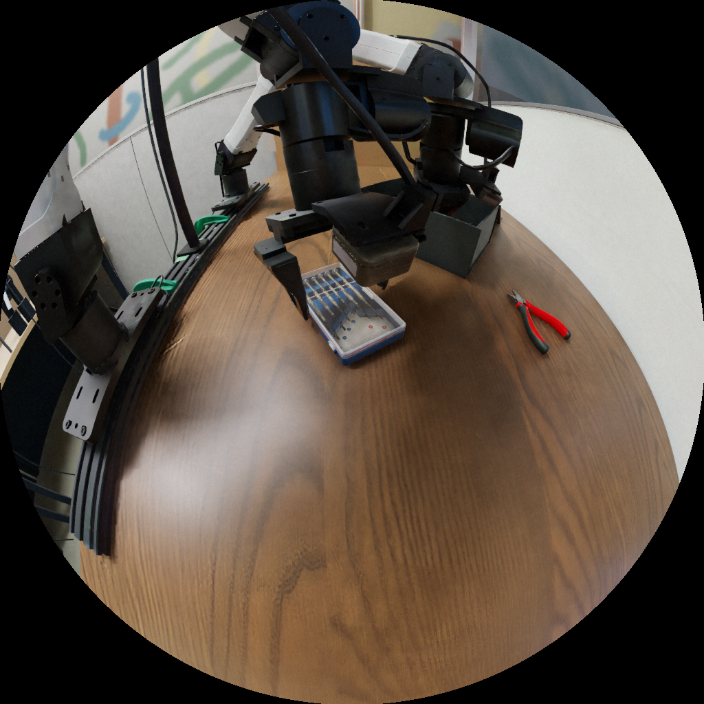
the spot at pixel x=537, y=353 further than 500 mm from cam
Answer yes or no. No
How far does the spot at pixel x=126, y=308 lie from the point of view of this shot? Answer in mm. The range from the camera to the spot at pixel x=126, y=308 is 208 mm.
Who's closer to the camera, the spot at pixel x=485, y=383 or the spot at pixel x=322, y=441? Depth-wise, of the spot at pixel x=485, y=383 and the spot at pixel x=322, y=441, the nearer is the spot at pixel x=322, y=441.
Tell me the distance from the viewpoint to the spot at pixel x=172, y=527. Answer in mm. The distance from the camera to the spot at pixel x=172, y=527 is 119 mm.
